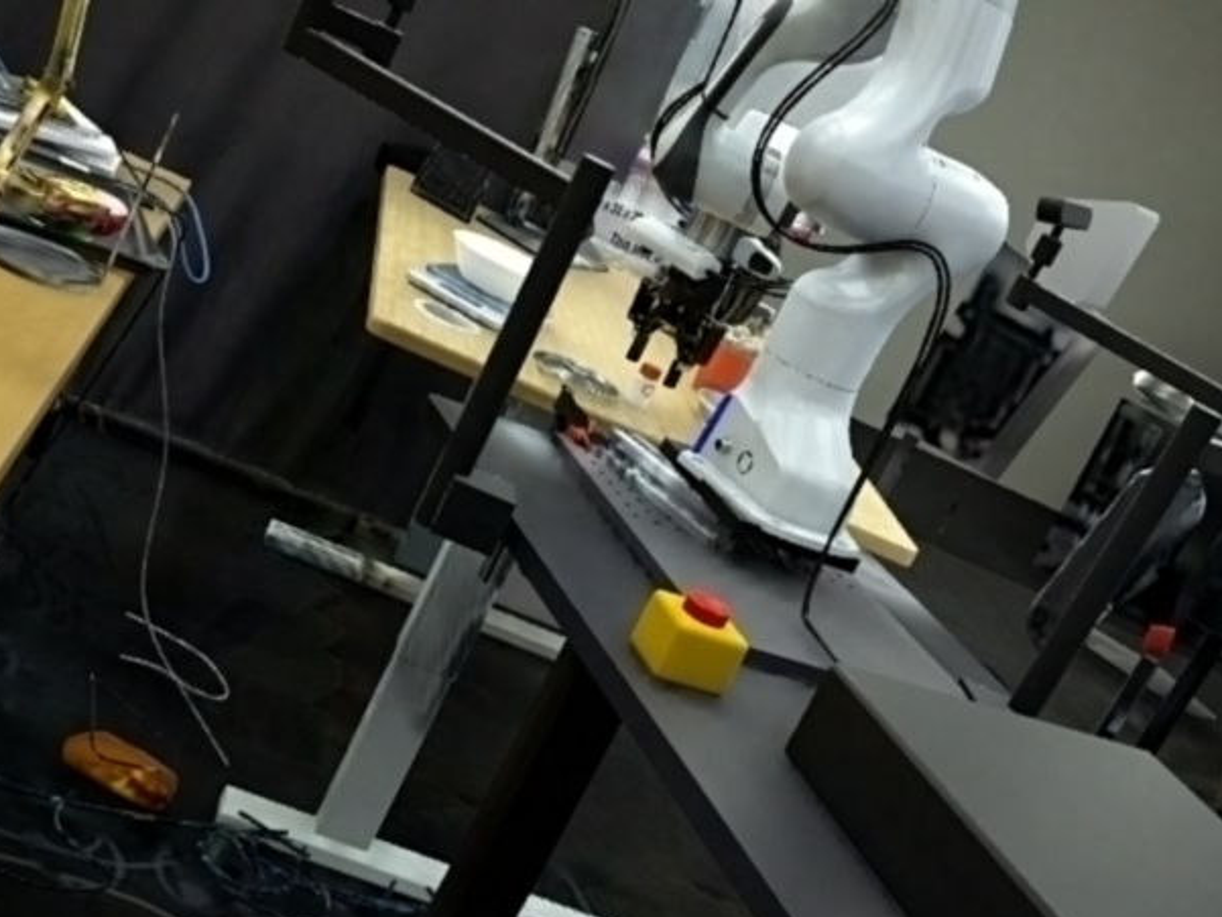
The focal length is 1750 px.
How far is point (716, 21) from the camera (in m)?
3.27
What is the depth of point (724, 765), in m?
1.34
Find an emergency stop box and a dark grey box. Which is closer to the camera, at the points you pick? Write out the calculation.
Emergency stop box: pixel (700, 657), depth ≈ 143.4 cm
Dark grey box: pixel (1076, 879), depth ≈ 119.3 cm
Compare the depths: 119.3 < 143.4
Answer: dark grey box
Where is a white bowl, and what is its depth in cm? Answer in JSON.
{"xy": [486, 267], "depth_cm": 228.9}
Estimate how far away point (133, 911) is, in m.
2.10
